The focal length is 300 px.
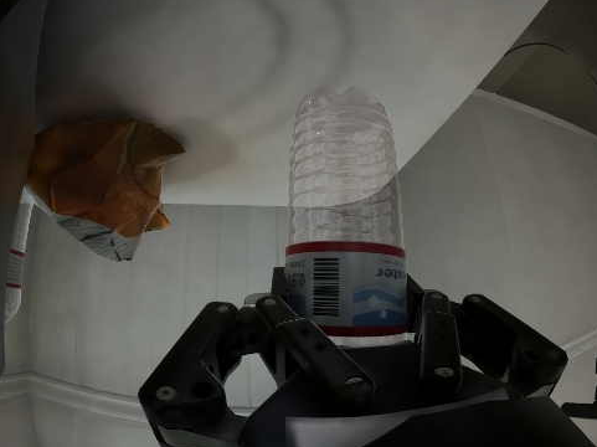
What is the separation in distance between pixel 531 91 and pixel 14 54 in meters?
1.653

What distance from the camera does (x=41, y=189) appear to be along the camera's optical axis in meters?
0.163

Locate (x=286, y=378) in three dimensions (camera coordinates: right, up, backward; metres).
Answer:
(-0.004, -0.054, -0.094)

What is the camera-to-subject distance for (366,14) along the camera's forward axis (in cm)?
12.1

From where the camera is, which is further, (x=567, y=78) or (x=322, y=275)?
(x=567, y=78)

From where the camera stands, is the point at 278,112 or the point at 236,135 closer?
the point at 278,112

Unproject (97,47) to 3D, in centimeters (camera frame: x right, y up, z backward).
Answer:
(-11.6, 10.2, -12.3)

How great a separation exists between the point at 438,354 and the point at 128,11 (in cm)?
19.6

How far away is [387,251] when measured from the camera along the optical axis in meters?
0.129

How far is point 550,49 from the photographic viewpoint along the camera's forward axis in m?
0.751

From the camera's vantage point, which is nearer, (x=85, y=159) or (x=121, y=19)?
(x=121, y=19)

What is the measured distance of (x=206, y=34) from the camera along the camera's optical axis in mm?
131

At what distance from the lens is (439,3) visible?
0.108 m

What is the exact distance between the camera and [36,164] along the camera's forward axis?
6.24 inches

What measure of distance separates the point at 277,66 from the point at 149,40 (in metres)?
0.077

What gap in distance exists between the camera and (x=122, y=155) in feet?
0.633

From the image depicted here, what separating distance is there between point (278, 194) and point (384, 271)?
0.240 meters
